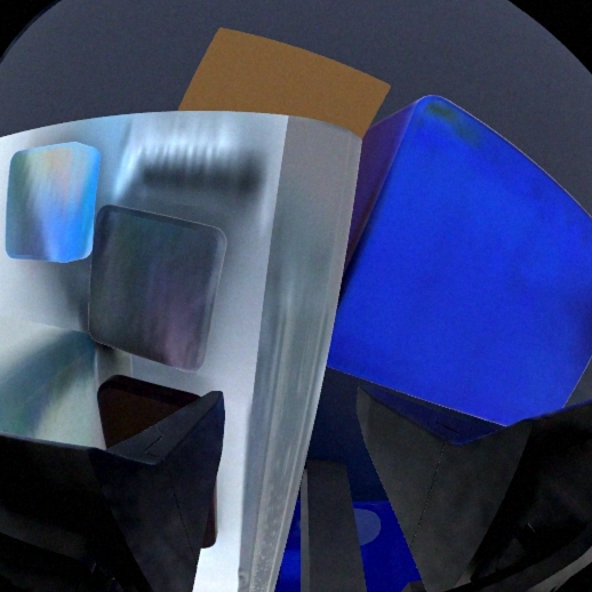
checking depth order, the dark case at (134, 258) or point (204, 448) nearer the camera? Point (204, 448)
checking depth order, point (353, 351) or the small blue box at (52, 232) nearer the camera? The small blue box at (52, 232)
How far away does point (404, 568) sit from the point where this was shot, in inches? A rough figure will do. 37 in
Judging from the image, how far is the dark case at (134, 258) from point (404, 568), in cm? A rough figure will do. 147 cm
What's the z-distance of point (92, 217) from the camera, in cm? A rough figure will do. 16 cm
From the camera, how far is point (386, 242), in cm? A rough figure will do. 40 cm
